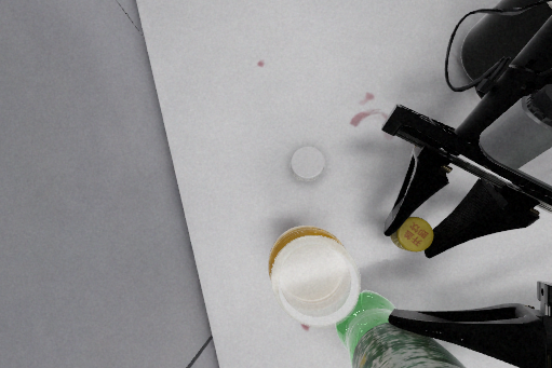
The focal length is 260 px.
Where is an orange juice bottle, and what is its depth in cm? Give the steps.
Position in the image: (299, 262)
Edges: (281, 308), (344, 246)
Size in the image = sqrt((344 - 281)**2 + (308 - 246)**2) = 88 px
Real size ~ 4.2 cm
Distance from the camera = focal length * real size / size in the image = 260 * 4.2 / 88 = 12.4 cm
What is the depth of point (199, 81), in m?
0.330
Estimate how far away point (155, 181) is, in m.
0.268
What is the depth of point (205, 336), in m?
0.285
